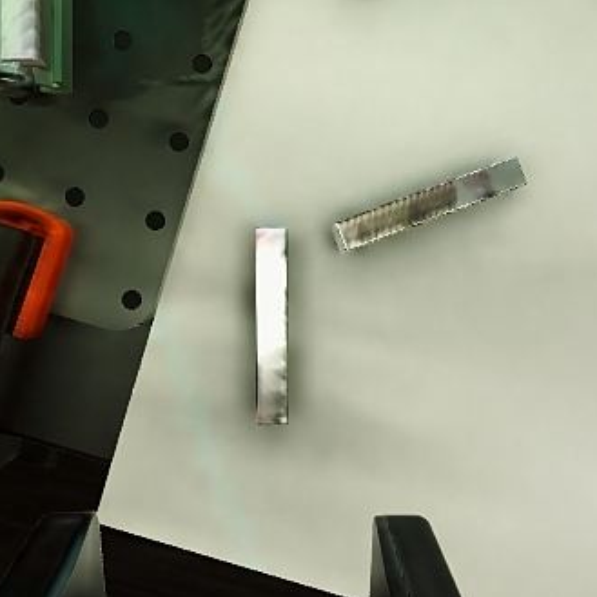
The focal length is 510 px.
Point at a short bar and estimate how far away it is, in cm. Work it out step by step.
Pixel: (269, 369)
Endpoints: (272, 227), (272, 424)
Apparent span = 424 - 227 = 197 px
Physical span: about 5.7 cm
Depth = focal length * physical span / apparent span = 510 * 5.7 / 197 = 14.8 cm
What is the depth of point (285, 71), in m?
0.162
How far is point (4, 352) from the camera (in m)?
0.167
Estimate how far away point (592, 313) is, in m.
0.159
